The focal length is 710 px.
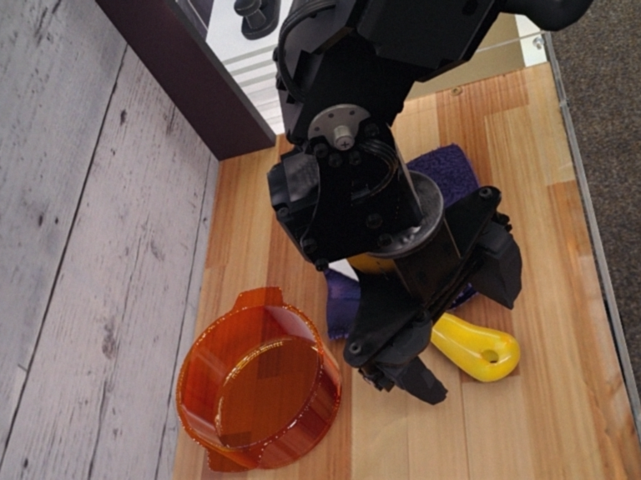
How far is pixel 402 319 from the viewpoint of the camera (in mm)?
292

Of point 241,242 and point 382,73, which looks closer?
point 382,73

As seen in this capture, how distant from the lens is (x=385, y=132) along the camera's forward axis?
0.21m

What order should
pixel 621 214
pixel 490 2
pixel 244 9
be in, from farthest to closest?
pixel 621 214 → pixel 244 9 → pixel 490 2

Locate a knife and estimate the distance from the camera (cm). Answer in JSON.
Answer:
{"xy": [472, 338], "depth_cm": 35.9}

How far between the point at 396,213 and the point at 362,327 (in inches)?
2.64

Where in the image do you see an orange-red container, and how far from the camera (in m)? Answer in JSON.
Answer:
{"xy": [229, 382], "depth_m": 0.420}

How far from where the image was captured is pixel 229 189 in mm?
520

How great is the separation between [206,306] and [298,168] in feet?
0.77

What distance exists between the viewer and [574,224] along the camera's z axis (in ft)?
1.28

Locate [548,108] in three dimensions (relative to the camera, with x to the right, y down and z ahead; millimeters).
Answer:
(143, -82, 445)

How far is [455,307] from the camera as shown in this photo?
389 mm

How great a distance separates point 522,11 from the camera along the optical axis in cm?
18.7

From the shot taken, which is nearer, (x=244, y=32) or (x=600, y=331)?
(x=600, y=331)

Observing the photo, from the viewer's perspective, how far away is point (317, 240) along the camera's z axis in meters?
0.24

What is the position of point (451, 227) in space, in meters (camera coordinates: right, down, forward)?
(0.057, -0.006, 0.310)

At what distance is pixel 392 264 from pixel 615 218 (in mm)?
809

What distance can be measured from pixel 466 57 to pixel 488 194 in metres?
0.14

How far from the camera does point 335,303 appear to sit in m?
0.42
